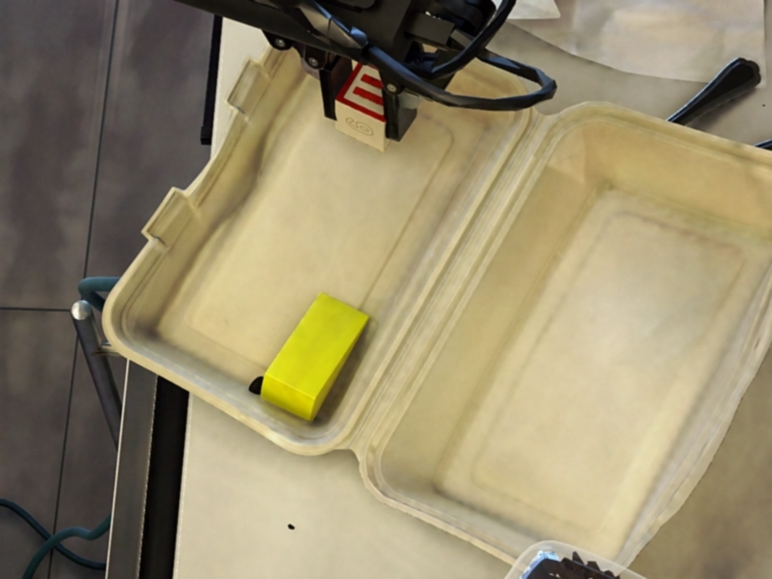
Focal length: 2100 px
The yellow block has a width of 3.2 cm.
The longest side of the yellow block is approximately 6.6 cm.
